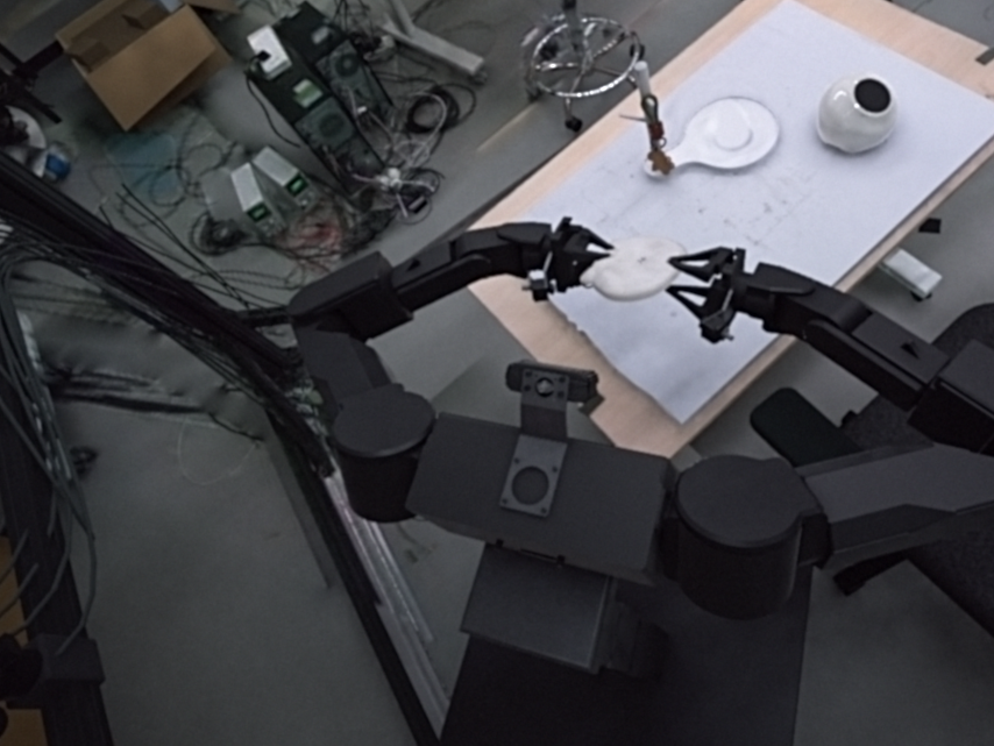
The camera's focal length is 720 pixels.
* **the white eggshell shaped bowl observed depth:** 1.2 meters
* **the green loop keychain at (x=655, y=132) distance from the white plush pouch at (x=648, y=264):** 0.3 meters
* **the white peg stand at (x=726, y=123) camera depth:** 1.3 meters
